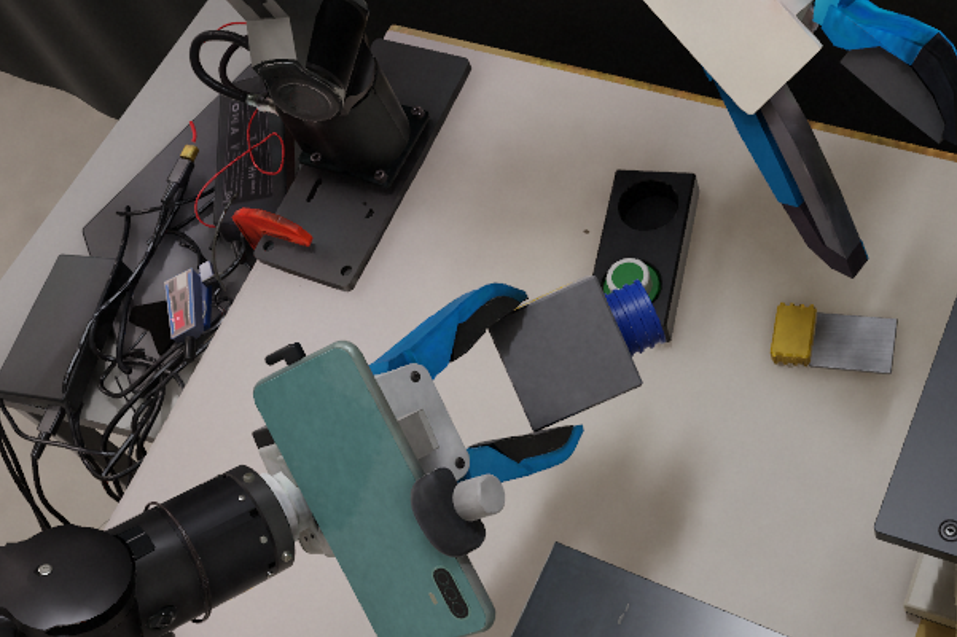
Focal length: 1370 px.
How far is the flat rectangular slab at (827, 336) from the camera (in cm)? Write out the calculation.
True size ≈ 8.4 cm
Edges: (774, 332), (894, 343)
Size in the image = √((894 - 774)² + (343 - 332)²) = 121 px
Distance from the camera = focal length × true size / size in the image = 1370 × 8.4 / 121 = 95.1 cm
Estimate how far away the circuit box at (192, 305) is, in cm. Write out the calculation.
True size ≈ 6.5 cm
Edges: (188, 269), (197, 338)
Size in the image = √((197 - 188)² + (338 - 269)²) = 70 px
Distance from the camera = focal length × true size / size in the image = 1370 × 6.5 / 70 = 127.2 cm
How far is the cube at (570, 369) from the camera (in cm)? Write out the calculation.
True size ≈ 7.1 cm
Edges: (539, 296), (588, 409)
Size in the image = √((588 - 539)² + (409 - 296)²) = 123 px
Distance from the camera = focal length × true size / size in the image = 1370 × 7.1 / 123 = 79.1 cm
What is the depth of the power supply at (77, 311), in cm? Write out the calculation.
True size ≈ 14.8 cm
Edges: (31, 404), (104, 258)
Size in the image = √((104 - 31)² + (404 - 258)²) = 163 px
Distance from the camera = focal length × true size / size in the image = 1370 × 14.8 / 163 = 124.4 cm
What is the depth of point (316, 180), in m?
1.184
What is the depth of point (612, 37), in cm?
134.5
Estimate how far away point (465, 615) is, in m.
0.630
